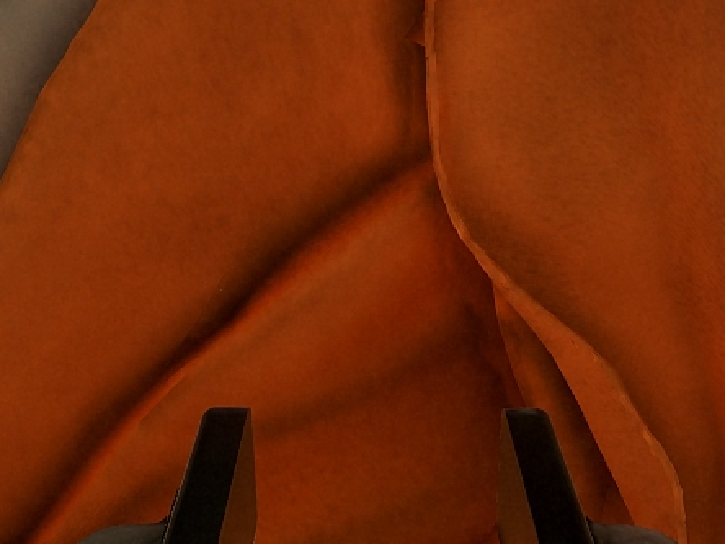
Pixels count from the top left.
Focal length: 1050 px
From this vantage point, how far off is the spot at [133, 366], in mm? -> That's 261 mm.
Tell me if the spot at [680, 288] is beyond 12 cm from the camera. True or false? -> true
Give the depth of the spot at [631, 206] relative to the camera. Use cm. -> 23.0 cm from the camera.
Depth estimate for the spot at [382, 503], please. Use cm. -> Roughly 25.1 cm.
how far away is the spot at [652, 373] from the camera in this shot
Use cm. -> I'd estimate 23.4 cm.
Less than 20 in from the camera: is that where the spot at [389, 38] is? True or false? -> true
